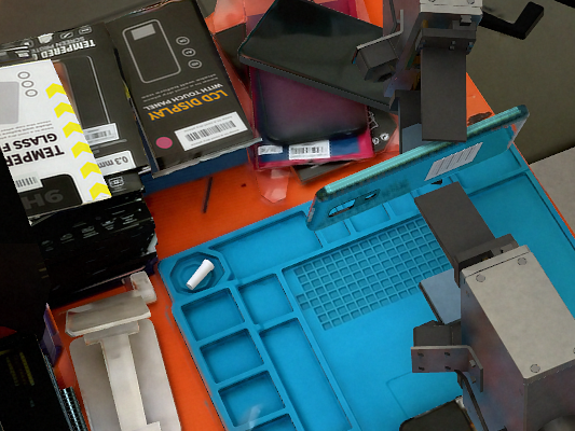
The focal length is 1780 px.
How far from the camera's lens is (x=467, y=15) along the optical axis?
119.9 cm

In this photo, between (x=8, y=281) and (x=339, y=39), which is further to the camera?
(x=339, y=39)

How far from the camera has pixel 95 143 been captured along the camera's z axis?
1.37m

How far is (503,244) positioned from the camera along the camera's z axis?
1043mm

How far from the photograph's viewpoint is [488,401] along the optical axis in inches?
42.51

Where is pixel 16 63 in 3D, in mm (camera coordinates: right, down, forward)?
(-216, -122, 1420)

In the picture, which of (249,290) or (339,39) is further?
(339,39)

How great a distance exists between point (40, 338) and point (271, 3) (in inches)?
16.92

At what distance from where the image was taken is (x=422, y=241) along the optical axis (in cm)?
138.6

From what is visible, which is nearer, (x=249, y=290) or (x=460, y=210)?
(x=460, y=210)

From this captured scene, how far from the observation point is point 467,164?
4.164 ft

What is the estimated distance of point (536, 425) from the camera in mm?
1027

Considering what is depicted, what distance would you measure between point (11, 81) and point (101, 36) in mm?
90

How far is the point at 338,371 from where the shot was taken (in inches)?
52.07

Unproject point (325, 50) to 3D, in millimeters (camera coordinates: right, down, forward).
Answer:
(32, -139, 1493)

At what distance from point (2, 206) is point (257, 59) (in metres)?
0.37

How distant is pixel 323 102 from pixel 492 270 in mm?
469
